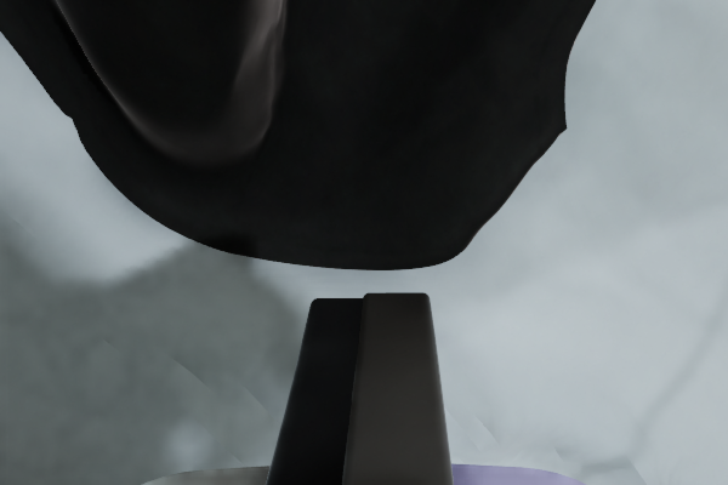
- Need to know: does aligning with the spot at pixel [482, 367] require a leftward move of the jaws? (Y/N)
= N
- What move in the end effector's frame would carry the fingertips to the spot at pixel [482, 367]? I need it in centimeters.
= right by 2.6, down by 5.0, forward by 9.0
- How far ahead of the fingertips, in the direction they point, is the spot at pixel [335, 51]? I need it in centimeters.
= 6.2
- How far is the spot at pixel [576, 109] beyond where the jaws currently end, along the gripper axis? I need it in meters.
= 0.104
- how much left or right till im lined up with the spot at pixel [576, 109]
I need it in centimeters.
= right by 4.9
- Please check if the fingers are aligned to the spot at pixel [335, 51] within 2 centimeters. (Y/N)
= N
